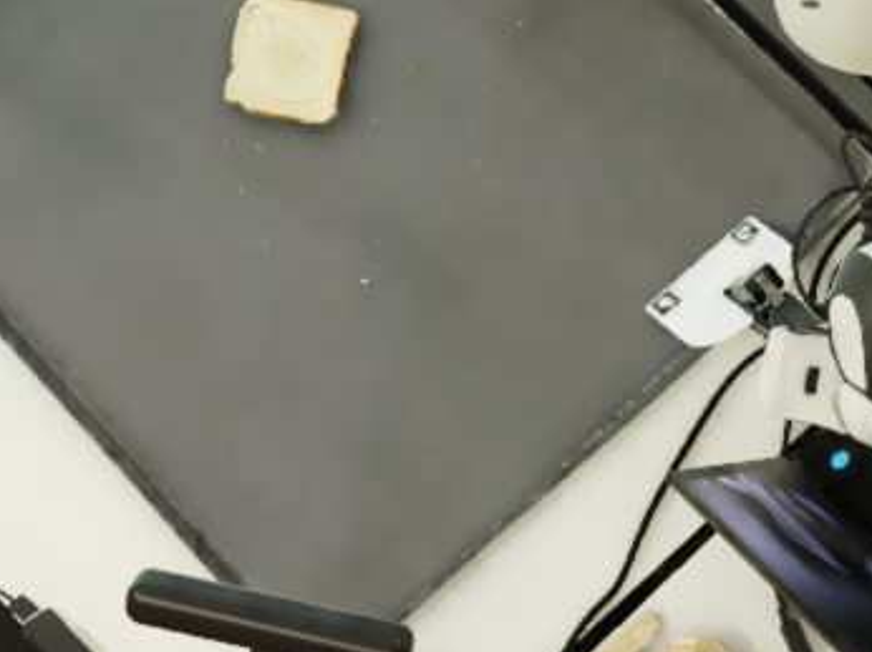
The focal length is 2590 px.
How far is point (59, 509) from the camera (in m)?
2.075
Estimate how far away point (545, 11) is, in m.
2.203
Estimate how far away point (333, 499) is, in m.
2.070
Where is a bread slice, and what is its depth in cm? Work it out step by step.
Position in the image: (283, 71)
Edge pixels: (239, 51), (317, 65)
Apparent span = √((317 − 239)² + (65 − 51)²) = 79 px
Physical span ≈ 6.7 cm
Depth = focal length × physical span ÷ apparent span = 2590 × 6.7 ÷ 79 = 219.7 cm
